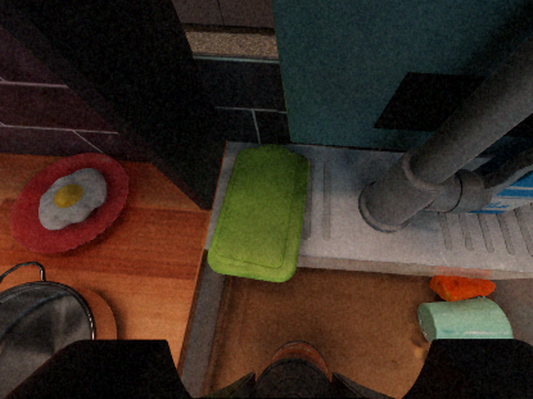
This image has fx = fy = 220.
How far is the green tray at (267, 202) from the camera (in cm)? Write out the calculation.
True span ≈ 12.7 cm
Opposite edges: (249, 278), (270, 143)
Apparent span = √((270 − 249)² + (278 − 143)²) = 137 px
Distance = focal length × true span ÷ apparent span = 220 × 12.7 ÷ 137 = 20.4 cm
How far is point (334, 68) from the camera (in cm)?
10.8
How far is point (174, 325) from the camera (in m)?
0.171
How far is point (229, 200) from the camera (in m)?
0.202
